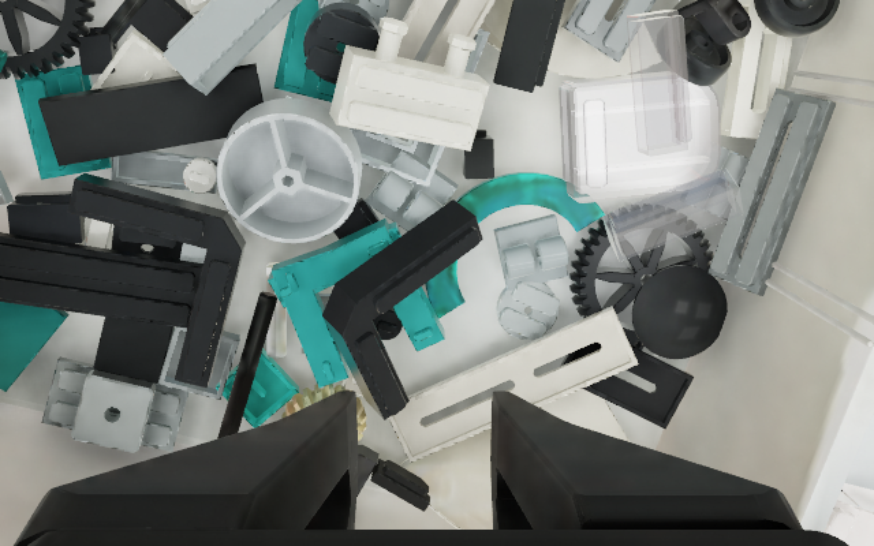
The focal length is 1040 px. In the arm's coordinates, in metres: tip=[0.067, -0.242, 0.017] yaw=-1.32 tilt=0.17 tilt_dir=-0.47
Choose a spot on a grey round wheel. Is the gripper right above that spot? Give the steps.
Grey round wheel: pixel (276, 141)
Going straight down, the gripper lands at: (391, 303)
Error right in the picture ~ -0.025 m
Error up in the picture ~ 0.036 m
Picture right, in the arm's axes = (cos(yaw), sin(yaw)) = (cos(-1.32), sin(-1.32)) = (0.248, -0.969)
Picture up, in the arm's axes = (-sin(yaw), cos(yaw)) = (0.969, 0.248)
Move = error right * picture right + error up * picture up = -0.025 * (0.248, -0.969) + 0.036 * (0.969, 0.248) = (0.029, 0.033) m
New position = tip + move = (0.067, -0.242) + (0.029, 0.033) = (0.096, -0.209) m
Distance to move = sqrt(0.029**2 + 0.033**2) = 0.044 m
Lined up (within 0.02 m)? 0.044 >= 0.02, so no
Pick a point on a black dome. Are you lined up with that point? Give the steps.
Black dome: pixel (667, 328)
Going straight down, the gripper lands at: (391, 303)
Error right in the picture ~ 0.070 m
Error up in the picture ~ -0.014 m
Picture right, in the arm's axes = (cos(yaw), sin(yaw)) = (cos(-1.32), sin(-1.32)) = (0.248, -0.969)
Picture up, in the arm's axes = (-sin(yaw), cos(yaw)) = (0.969, 0.248)
Move = error right * picture right + error up * picture up = 0.070 * (0.248, -0.969) + (-0.014) * (0.969, 0.248) = (0.004, -0.071) m
New position = tip + move = (0.067, -0.242) + (0.004, -0.071) = (0.071, -0.313) m
Distance to move = sqrt(0.004**2 + (-0.071)**2) = 0.071 m
Lined up (within 0.02 m)? 0.071 >= 0.02, so no
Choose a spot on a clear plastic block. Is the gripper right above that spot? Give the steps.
Clear plastic block: pixel (654, 212)
Going straight down, the gripper lands at: (391, 303)
Error right in the picture ~ 0.063 m
Error up in the picture ~ 0.018 m
Picture right, in the arm's axes = (cos(yaw), sin(yaw)) = (cos(-1.32), sin(-1.32)) = (0.248, -0.969)
Picture up, in the arm's axes = (-sin(yaw), cos(yaw)) = (0.969, 0.248)
Move = error right * picture right + error up * picture up = 0.063 * (0.248, -0.969) + 0.018 * (0.969, 0.248) = (0.033, -0.057) m
New position = tip + move = (0.067, -0.242) + (0.033, -0.057) = (0.100, -0.299) m
Distance to move = sqrt(0.033**2 + (-0.057)**2) = 0.066 m
Lined up (within 0.02 m)? 0.066 >= 0.02, so no
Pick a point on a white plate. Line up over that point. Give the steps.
White plate: pixel (490, 371)
Going straight down, the gripper lands at: (391, 303)
Error right in the picture ~ 0.027 m
Error up in the picture ~ -0.025 m
Picture right, in the arm's axes = (cos(yaw), sin(yaw)) = (cos(-1.32), sin(-1.32)) = (0.248, -0.969)
Picture up, in the arm's axes = (-sin(yaw), cos(yaw)) = (0.969, 0.248)
Move = error right * picture right + error up * picture up = 0.027 * (0.248, -0.969) + (-0.025) * (0.969, 0.248) = (-0.018, -0.032) m
New position = tip + move = (0.067, -0.242) + (-0.018, -0.032) = (0.049, -0.274) m
Distance to move = sqrt((-0.018)**2 + (-0.032)**2) = 0.037 m
Lined up to begin with (within 0.02 m)? 0.037 >= 0.02, so no
